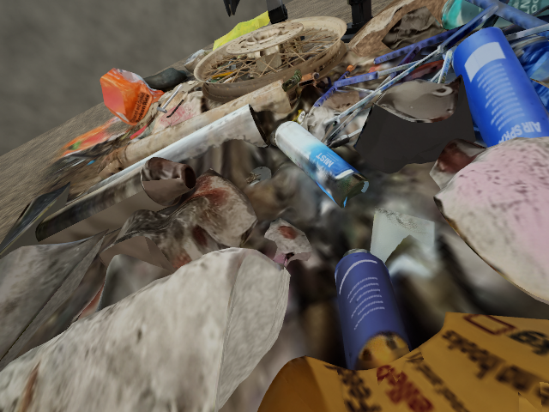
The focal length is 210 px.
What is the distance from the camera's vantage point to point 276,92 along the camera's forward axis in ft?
1.591

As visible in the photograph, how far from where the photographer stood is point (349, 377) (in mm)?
150

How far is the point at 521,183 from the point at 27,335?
603 millimetres

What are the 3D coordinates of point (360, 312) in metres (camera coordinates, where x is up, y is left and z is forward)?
(-0.097, -0.078, 0.194)

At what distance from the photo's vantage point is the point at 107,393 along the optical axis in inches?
5.10

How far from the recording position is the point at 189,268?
14.9 centimetres

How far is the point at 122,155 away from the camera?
23.31 inches

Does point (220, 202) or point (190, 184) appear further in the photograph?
point (190, 184)

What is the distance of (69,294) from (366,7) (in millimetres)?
1090

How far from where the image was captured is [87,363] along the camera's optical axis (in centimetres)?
15.0

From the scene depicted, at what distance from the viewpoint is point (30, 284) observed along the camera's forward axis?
0.324 metres

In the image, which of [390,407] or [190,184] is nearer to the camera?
[390,407]

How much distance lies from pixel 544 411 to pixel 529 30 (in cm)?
46.5

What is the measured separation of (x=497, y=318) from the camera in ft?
0.536

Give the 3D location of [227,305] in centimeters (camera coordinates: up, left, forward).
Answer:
(-5.9, 2.8, 12.7)

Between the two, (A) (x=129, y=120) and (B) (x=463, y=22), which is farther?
(A) (x=129, y=120)

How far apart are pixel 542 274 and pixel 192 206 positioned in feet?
1.146
